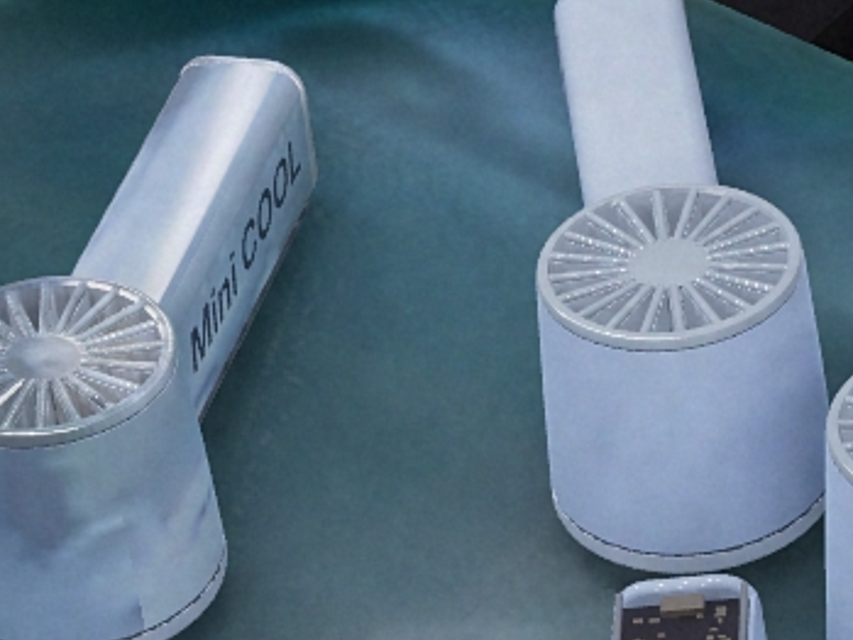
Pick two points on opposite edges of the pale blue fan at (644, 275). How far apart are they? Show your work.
True size ≈ 5.5 cm
Opposite edges: (535, 284), (806, 262)
Size in pixels = √((806 − 535)² + (284 − 262)²) = 272 px
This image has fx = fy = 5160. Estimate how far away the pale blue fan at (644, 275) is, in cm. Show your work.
Distance from the camera = focal length × true size ÷ size in pixels = 5160 × 5.5 ÷ 272 = 104.3 cm
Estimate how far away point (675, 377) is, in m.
1.024
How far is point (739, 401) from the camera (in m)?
1.031
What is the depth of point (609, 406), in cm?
103.3
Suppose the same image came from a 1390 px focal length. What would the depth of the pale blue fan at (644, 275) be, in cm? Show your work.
Distance from the camera = focal length × true size ÷ size in pixels = 1390 × 5.5 ÷ 272 = 28.1 cm
